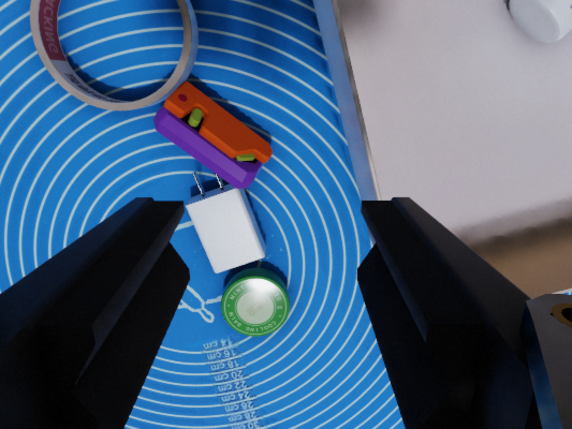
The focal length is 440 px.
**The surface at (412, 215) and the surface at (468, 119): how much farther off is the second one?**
0.177 meters

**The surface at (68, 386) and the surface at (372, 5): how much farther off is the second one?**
0.191 meters

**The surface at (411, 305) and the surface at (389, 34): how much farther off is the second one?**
0.192 meters

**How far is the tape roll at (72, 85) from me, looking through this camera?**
0.242 meters

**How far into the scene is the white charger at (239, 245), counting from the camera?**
0.271 meters

